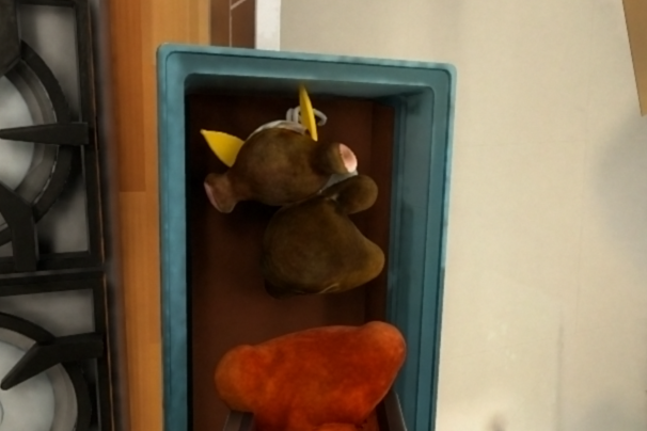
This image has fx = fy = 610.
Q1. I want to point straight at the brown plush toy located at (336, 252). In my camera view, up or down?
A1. up

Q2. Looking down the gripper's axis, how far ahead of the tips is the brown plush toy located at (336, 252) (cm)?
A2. 2.0 cm

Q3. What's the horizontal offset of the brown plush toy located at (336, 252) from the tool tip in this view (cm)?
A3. 0.7 cm to the right

